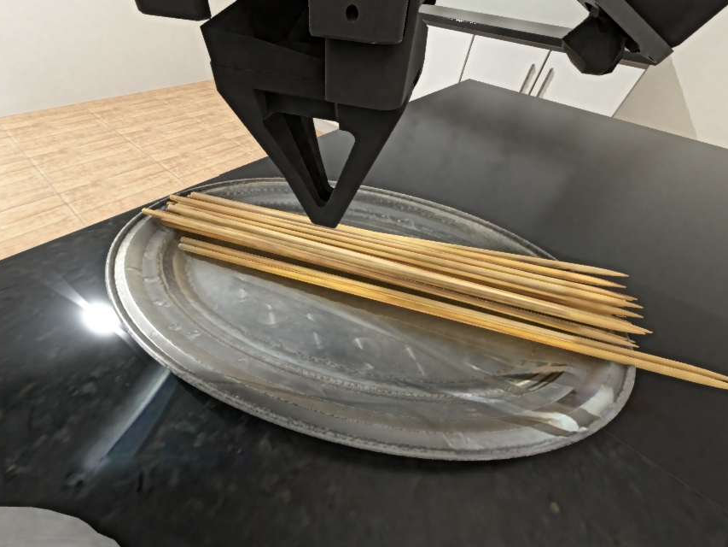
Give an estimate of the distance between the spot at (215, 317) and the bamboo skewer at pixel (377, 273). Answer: approx. 10.4 centimetres
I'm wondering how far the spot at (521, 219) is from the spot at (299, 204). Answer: approx. 21.6 centimetres
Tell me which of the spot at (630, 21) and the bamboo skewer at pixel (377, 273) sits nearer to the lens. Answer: the spot at (630, 21)
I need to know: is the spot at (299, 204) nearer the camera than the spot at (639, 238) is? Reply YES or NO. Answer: YES
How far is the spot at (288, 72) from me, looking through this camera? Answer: approx. 8.6 centimetres
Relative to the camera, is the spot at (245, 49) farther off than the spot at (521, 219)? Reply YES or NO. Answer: NO
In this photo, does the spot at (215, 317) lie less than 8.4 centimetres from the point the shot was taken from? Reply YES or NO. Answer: NO
